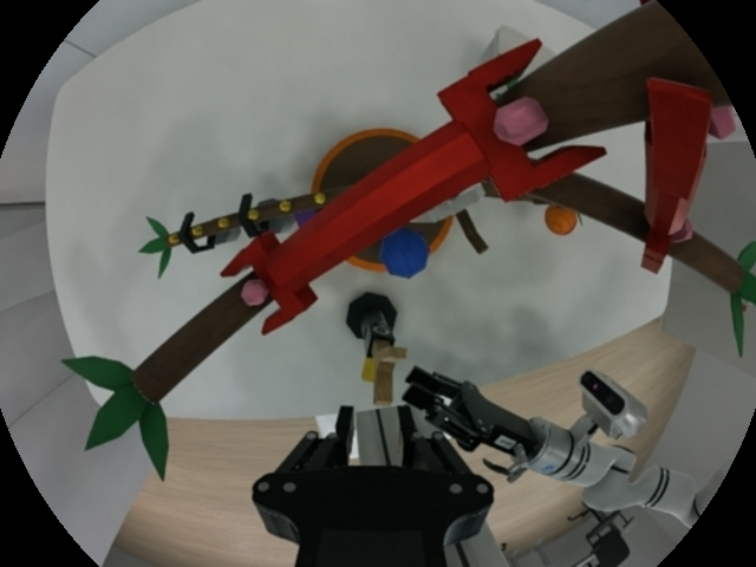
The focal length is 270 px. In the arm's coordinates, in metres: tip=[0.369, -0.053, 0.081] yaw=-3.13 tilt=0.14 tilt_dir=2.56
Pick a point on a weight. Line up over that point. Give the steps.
Weight: at (232, 236)
Going straight down, the gripper lands at: (359, 326)
Gap right in the picture ≈ -0.105 m
Gap up in the picture ≈ 0.100 m
Picture right, in the arm's axes = (cos(yaw), sin(yaw)) = (cos(-3.13), sin(-3.13)) = (-1.000, -0.012)
Picture up, in the arm's axes = (-sin(yaw), cos(yaw)) = (0.012, -1.000)
Move = gap right * picture right + gap up * picture up = -0.105 * (-1.000, -0.012) + 0.100 * (0.012, -1.000) = (0.106, -0.099) m
Goal = tip + move = (0.369, -0.053) + (0.106, -0.099) = (0.475, -0.152) m
Length of the move = sqrt(0.106^2 + (-0.099)^2) = 0.145 m
Lined up to begin with (within 0.02 m)? 0.145 >= 0.02, so no
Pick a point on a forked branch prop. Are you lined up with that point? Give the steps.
Forked branch prop: at (386, 366)
Going straight down, the gripper lands at: (359, 326)
Gap right in the picture ≈ 0.013 m
Gap up in the picture ≈ 0.010 m (as if seen from straight overhead; perspective puts the point's pixel below the landing spot)
Picture right, in the arm's axes = (cos(yaw), sin(yaw)) = (cos(-3.13), sin(-3.13)) = (-1.000, -0.012)
Picture up, in the arm's axes = (-sin(yaw), cos(yaw)) = (0.012, -1.000)
Move = gap right * picture right + gap up * picture up = 0.013 * (-1.000, -0.012) + 0.010 * (0.012, -1.000) = (-0.013, -0.010) m
Goal = tip + move = (0.369, -0.053) + (-0.013, -0.010) = (0.356, -0.063) m
Length of the move = sqrt((-0.013)^2 + (-0.010)^2) = 0.016 m
Lined up (within 0.02 m)? 0.016 < 0.02, so yes
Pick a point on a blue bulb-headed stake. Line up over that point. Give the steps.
Blue bulb-headed stake: at (401, 261)
Going straight down, the gripper lands at: (359, 326)
Gap right in the picture ≈ 0.023 m
Gap up in the picture ≈ 0.082 m
Picture right, in the arm's axes = (cos(yaw), sin(yaw)) = (cos(-3.13), sin(-3.13)) = (-1.000, -0.012)
Picture up, in the arm's axes = (-sin(yaw), cos(yaw)) = (0.012, -1.000)
Move = gap right * picture right + gap up * picture up = 0.023 * (-1.000, -0.012) + 0.082 * (0.012, -1.000) = (-0.022, -0.082) m
Goal = tip + move = (0.369, -0.053) + (-0.022, -0.082) = (0.347, -0.135) m
Length of the move = sqrt((-0.022)^2 + (-0.082)^2) = 0.085 m
Lined up to begin with (within 0.02 m)? 0.085 >= 0.02, so no
